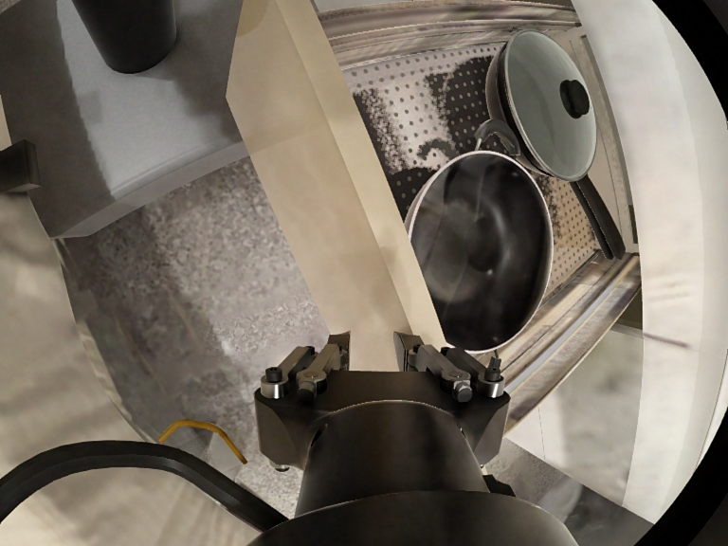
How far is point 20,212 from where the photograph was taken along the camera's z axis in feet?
0.663

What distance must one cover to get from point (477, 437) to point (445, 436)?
0.033 meters

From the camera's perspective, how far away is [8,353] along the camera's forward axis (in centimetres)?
16.5

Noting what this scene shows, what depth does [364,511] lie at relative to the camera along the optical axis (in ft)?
0.135

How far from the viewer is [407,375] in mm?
138

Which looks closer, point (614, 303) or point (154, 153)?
point (614, 303)

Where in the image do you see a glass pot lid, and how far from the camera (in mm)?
[565, 151], 394 mm

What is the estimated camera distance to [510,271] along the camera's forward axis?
45.3 cm

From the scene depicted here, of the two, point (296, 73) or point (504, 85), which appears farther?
point (504, 85)

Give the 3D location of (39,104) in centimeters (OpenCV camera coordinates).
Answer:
(-51.1, -26.5, 35.0)

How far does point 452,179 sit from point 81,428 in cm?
45.9

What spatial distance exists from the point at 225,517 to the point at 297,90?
45.4 cm

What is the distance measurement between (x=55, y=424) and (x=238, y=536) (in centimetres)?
27.1

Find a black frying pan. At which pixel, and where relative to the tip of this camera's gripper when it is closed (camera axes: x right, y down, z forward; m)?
(590, 188), offset (0.330, -0.167, 0.212)

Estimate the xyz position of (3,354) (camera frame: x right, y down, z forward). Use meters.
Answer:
(-0.263, 0.060, 0.160)

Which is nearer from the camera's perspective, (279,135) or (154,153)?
(279,135)

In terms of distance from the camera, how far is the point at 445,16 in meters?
0.263

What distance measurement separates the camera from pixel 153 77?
16.84 inches

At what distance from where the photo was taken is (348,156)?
0.179 metres
